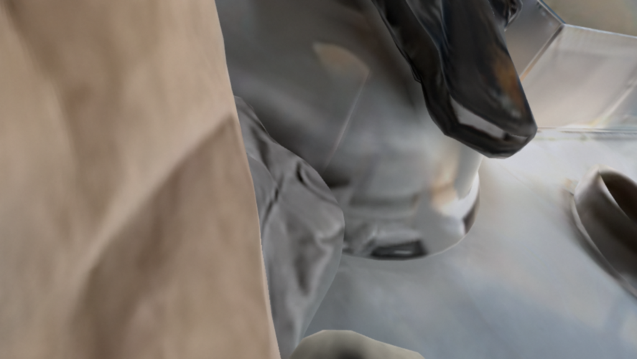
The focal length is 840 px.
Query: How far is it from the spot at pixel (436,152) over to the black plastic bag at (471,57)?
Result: 1.6 inches
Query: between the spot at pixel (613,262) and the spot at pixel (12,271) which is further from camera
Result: the spot at pixel (613,262)
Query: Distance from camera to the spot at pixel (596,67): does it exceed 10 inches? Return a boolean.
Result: true
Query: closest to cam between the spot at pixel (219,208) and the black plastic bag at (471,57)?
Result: the spot at pixel (219,208)
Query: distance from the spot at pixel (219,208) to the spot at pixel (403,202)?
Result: 6.8 inches
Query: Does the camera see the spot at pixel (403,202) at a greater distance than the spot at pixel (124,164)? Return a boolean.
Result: true
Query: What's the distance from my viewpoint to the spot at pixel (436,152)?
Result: 13.4 inches
